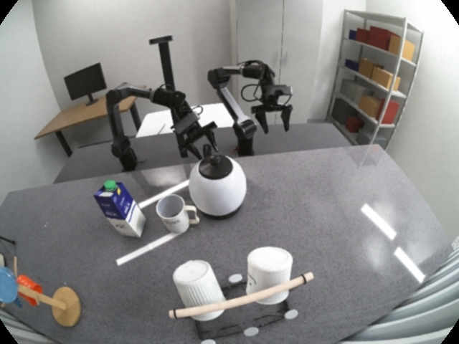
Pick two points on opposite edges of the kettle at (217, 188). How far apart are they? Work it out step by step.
Actual size ≈ 15.6 cm
Edge pixels: (190, 192), (245, 185)
Size in the image = √((245 - 190)² + (192 - 185)²) = 55 px
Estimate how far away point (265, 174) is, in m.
0.699
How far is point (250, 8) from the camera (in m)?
1.251
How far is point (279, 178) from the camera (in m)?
0.683
